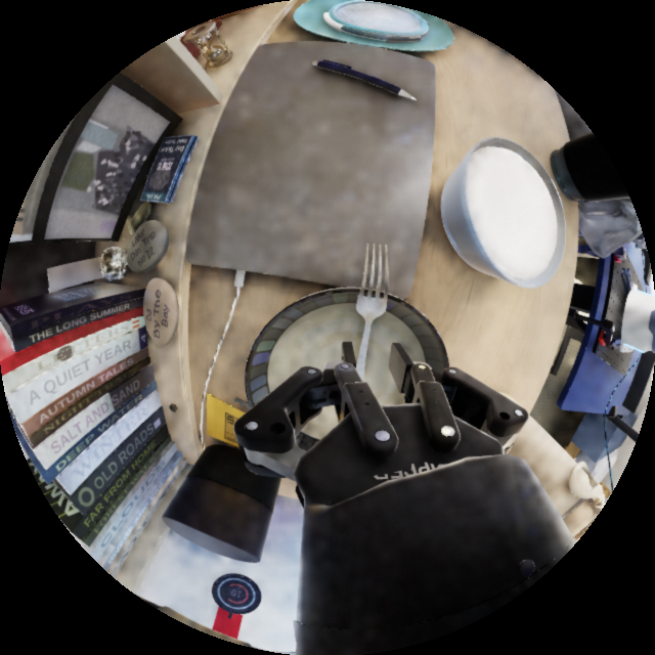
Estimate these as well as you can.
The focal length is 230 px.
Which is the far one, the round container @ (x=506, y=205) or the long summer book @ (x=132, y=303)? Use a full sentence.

Out of the round container @ (x=506, y=205) and the long summer book @ (x=132, y=303), the one further from the camera is the long summer book.

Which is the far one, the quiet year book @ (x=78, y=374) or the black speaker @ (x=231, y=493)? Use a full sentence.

Out of the quiet year book @ (x=78, y=374) and the black speaker @ (x=231, y=493), the one further from the camera is the black speaker.

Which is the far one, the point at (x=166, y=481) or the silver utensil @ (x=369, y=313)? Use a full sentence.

Out of the point at (x=166, y=481) and the silver utensil @ (x=369, y=313), the one further from the camera is the point at (x=166, y=481).

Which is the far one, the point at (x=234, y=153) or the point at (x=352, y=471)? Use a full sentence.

Out of the point at (x=234, y=153) and the point at (x=352, y=471), the one further from the camera is the point at (x=234, y=153).

